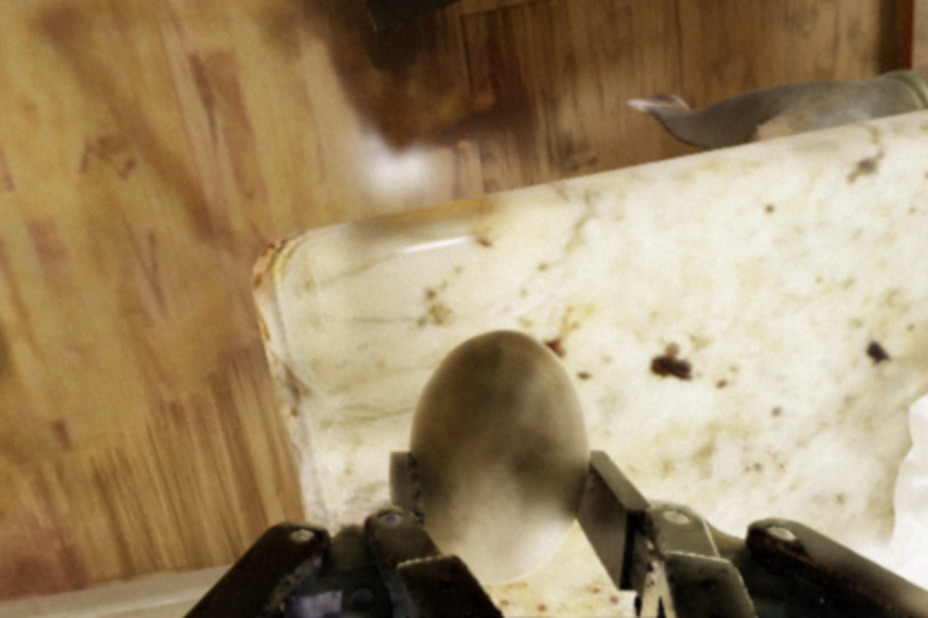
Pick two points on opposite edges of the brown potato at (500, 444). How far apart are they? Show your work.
Real size ≈ 7.0 cm
Opposite edges: (479, 333), (525, 577)
Apparent size = √((525 − 479)² + (577 − 333)²) = 248 px
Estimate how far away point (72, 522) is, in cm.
122.1
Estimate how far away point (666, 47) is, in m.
1.01
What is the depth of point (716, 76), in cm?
102.8
